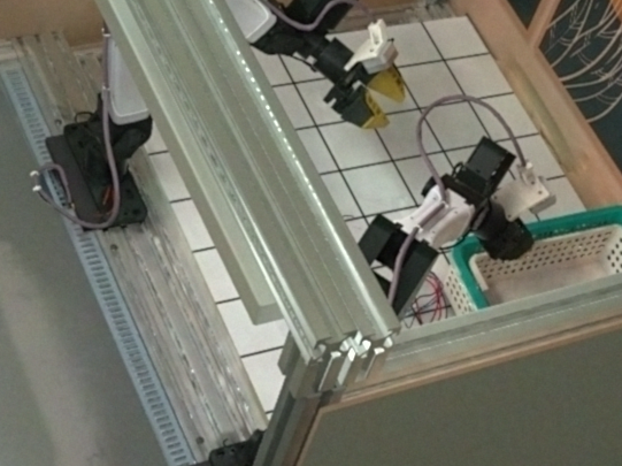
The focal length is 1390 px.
From the camera's viewpoint, the farther of point (214, 421) and point (89, 29) is point (89, 29).
From the camera's viewpoint, the farther of point (276, 440) and point (74, 193) is point (74, 193).
From the camera's viewpoint, the farther of point (194, 305) and point (620, 441) is point (194, 305).
The depth of point (233, 307) is 2.1 meters.
In the real scene, point (194, 305) and point (276, 440) are separated by 1.1 meters, point to point.
As the crow flies, point (214, 421) to point (89, 29) is 0.8 meters.
